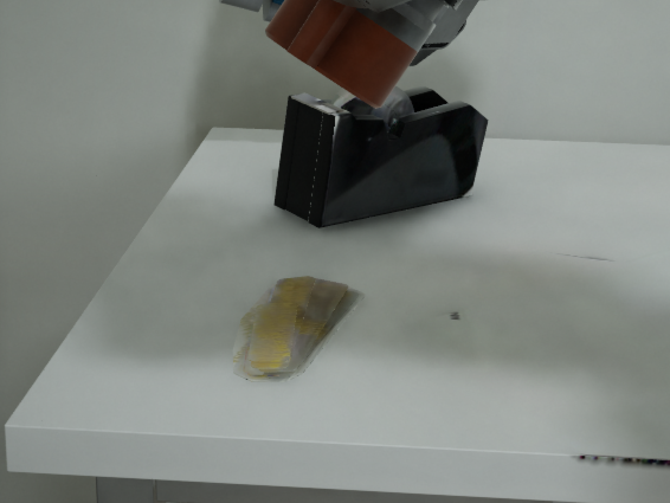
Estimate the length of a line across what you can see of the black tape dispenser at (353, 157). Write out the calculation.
Actual size ≈ 12.7 cm
Opposite edges: (279, 162), (480, 151)
Apparent size = √((480 − 279)² + (162 − 151)²) = 201 px
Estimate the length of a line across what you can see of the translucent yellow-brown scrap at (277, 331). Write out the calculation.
Actual size ≈ 2.3 cm
Opposite edges: (253, 328), (293, 334)
Apparent size = √((293 − 253)² + (334 − 328)²) = 40 px
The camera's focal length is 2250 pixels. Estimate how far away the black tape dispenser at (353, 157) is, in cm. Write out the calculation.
Distance = focal length × actual size / apparent size = 2250 × 12.7 / 201 = 142.2 cm
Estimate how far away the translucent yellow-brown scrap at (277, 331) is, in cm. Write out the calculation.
Distance = focal length × actual size / apparent size = 2250 × 2.3 / 40 = 129.4 cm
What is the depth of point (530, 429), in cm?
109.4
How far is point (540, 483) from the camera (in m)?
1.072
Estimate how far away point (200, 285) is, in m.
1.275
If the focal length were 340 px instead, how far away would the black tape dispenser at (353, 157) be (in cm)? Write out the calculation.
Distance = focal length × actual size / apparent size = 340 × 12.7 / 201 = 21.5 cm
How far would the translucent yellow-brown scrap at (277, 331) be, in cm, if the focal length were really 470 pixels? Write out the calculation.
Distance = focal length × actual size / apparent size = 470 × 2.3 / 40 = 27.0 cm
